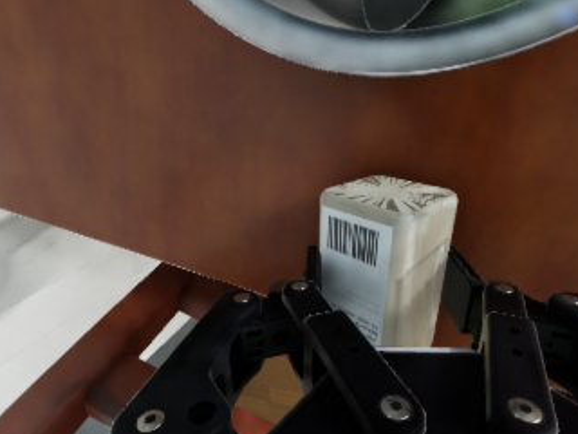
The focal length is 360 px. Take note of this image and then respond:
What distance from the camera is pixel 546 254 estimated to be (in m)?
0.155

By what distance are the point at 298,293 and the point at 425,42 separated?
3.01 inches

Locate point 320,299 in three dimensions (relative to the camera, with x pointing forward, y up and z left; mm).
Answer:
(112, -27, -11)

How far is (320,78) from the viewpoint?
169mm

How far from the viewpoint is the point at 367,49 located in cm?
8.1

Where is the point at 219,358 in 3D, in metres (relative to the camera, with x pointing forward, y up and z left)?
(0.094, -0.038, 0.017)

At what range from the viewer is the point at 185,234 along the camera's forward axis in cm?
23.0

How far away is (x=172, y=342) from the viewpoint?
146.0 centimetres

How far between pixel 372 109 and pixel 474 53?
0.093m

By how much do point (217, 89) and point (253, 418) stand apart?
0.668ft

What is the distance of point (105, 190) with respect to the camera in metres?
0.242

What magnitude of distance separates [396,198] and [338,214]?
2.2 cm

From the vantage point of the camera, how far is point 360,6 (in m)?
0.147

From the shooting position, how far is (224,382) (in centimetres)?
9.8

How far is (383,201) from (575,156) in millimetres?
83

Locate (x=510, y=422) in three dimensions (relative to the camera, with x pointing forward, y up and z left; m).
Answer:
(0.063, -0.039, -0.042)

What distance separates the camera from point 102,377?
0.246 meters
